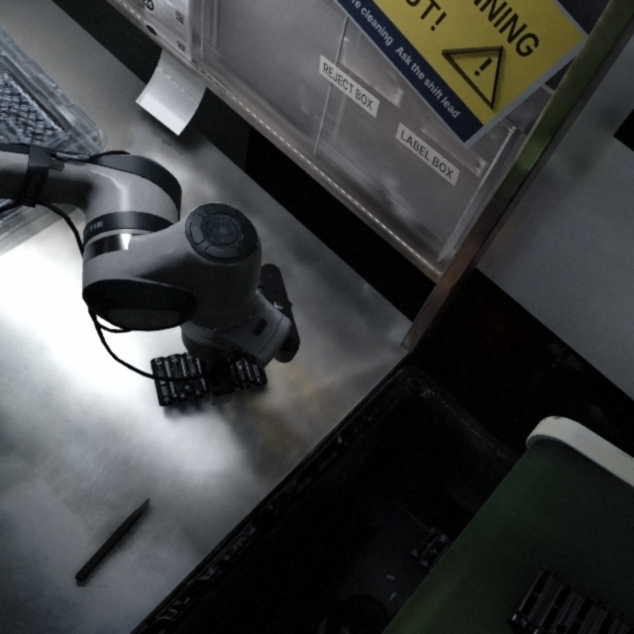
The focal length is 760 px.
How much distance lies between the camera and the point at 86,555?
3.021 ft

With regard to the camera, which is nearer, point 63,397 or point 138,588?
point 138,588

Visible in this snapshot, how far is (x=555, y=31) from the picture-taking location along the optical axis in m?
0.626

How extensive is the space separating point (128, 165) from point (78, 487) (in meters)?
0.428

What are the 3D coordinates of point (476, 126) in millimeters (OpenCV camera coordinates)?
(159, -190, 753)

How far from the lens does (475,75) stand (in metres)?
0.713

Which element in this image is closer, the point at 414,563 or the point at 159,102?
the point at 159,102

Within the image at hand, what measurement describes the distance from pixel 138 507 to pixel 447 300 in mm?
474

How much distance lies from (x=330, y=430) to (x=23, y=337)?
43.9 cm

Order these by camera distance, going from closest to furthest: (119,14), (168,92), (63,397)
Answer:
(63,397) → (168,92) → (119,14)

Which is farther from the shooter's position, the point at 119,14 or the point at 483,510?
the point at 119,14

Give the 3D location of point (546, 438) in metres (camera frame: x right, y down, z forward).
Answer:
(0.252, 0.134, 0.831)

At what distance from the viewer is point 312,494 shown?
1.091 metres

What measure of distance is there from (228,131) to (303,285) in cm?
118.8

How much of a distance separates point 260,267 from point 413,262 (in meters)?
0.272

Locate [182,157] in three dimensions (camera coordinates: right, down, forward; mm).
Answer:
(-215, -256, 1209)

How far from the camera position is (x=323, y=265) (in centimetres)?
115.9

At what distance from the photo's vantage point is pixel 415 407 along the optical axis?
115.7cm

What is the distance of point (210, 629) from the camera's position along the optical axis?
45.89 inches

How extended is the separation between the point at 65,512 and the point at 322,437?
0.343 m

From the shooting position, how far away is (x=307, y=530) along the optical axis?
126.2 cm

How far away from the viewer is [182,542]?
0.945 metres

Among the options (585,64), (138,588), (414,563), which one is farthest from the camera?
(414,563)
